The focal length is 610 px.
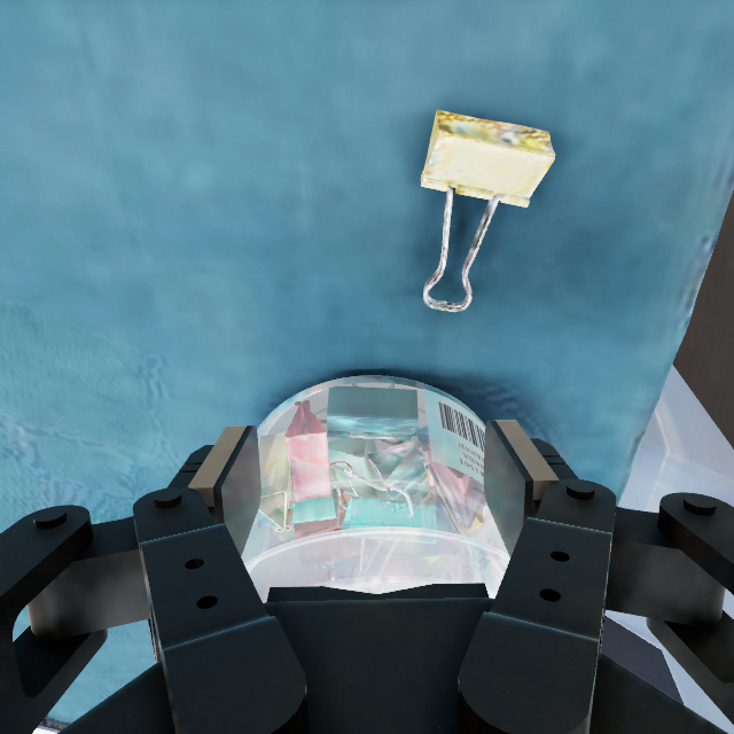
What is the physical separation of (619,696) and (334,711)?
31 mm

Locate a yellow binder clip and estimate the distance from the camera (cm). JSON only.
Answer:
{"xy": [473, 156], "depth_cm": 16.3}

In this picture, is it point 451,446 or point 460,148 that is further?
point 451,446

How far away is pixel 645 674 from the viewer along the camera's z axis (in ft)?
2.204

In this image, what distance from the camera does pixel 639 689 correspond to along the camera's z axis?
67 mm

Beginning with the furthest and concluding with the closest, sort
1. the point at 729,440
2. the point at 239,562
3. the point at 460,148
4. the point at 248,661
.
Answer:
the point at 729,440 > the point at 460,148 > the point at 239,562 > the point at 248,661

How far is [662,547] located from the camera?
3.98 inches

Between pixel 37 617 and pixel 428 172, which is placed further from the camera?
pixel 428 172

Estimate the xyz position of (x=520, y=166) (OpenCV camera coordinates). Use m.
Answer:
(0.042, -0.054, 0.165)

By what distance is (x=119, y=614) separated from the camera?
105 millimetres

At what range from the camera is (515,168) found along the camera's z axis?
0.544 ft

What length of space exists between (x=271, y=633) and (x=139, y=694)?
0.018m

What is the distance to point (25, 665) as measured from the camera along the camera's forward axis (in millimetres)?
98

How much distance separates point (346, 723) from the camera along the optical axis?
63 mm

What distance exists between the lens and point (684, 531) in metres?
0.098

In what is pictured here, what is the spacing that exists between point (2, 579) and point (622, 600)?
0.099 meters

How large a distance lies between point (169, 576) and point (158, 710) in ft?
0.056

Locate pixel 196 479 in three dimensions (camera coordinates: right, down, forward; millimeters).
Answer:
(-34, 22, 120)
